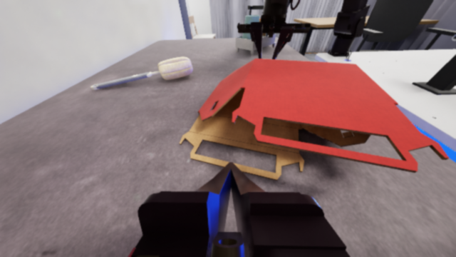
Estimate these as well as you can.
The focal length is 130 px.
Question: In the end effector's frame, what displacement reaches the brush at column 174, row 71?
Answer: 16.8 centimetres left / 12.9 centimetres up / 30.0 centimetres forward

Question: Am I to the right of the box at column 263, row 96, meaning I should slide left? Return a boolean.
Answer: False

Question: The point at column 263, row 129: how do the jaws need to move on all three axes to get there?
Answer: 5.6 centimetres right / 0.8 centimetres up / 11.3 centimetres forward

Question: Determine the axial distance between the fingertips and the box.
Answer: About 7.9 centimetres

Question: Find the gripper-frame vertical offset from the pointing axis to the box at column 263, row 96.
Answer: 6.7 centimetres up

